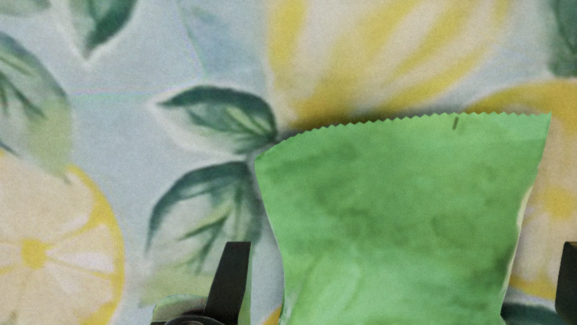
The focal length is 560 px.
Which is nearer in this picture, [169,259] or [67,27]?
[67,27]

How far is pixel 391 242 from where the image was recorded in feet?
0.547

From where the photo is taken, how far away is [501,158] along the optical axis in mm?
169

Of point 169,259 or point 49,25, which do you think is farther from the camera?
point 169,259

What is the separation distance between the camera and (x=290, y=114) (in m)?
0.173

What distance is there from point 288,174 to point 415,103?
4.4 centimetres

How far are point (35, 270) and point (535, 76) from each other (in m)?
0.174

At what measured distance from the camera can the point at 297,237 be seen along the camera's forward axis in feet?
0.580

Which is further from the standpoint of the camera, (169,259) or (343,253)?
(169,259)

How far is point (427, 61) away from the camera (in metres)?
0.166

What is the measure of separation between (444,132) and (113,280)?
0.396 feet

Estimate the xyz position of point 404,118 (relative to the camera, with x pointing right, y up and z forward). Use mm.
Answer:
(34, 13, 164)

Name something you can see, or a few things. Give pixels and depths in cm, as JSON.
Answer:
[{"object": "green sachet", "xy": [451, 224], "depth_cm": 16.9}]

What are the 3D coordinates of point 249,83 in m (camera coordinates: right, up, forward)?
(-0.012, 0.024, 0.171)

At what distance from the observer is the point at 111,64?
0.171m

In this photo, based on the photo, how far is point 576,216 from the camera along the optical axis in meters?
0.178

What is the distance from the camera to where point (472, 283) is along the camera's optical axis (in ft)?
0.563
